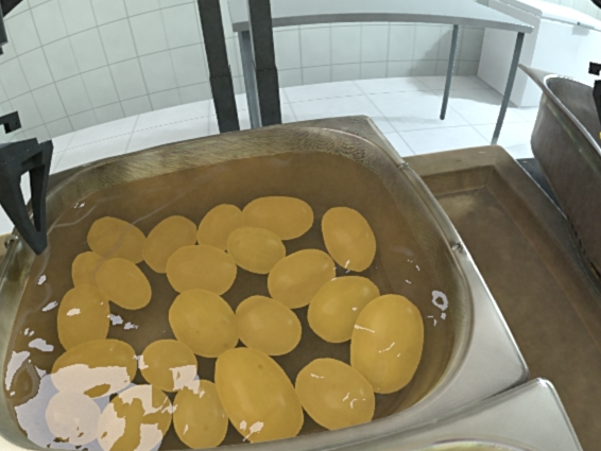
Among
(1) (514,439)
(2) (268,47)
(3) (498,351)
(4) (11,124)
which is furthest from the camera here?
(2) (268,47)

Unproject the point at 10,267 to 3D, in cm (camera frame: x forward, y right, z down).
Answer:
(20.6, -21.9, 3.2)

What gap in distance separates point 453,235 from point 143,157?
258 millimetres

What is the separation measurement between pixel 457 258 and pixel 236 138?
20.7 centimetres

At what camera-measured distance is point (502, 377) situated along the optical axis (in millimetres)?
142

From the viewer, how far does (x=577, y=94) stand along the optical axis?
0.362m

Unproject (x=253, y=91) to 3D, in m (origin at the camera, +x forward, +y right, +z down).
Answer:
(1.400, -0.194, -0.556)

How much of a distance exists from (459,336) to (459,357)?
0.75 inches

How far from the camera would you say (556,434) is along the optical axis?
4.45 inches

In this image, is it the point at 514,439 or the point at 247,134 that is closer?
the point at 514,439

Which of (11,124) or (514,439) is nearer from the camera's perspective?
(514,439)

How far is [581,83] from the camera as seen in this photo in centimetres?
35.1

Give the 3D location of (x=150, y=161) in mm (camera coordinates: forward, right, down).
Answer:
(297, -135, -57)

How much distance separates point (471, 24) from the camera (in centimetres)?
126.6

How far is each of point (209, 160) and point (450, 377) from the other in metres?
0.258

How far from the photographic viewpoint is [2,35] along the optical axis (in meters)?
0.185

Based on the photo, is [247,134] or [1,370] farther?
[247,134]

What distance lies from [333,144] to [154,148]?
0.161m

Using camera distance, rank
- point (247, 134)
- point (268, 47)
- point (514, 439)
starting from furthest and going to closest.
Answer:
point (268, 47) > point (247, 134) > point (514, 439)

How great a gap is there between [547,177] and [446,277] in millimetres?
253

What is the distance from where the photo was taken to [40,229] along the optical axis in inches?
8.16

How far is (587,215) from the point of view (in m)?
0.257

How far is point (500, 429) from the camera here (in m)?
0.120
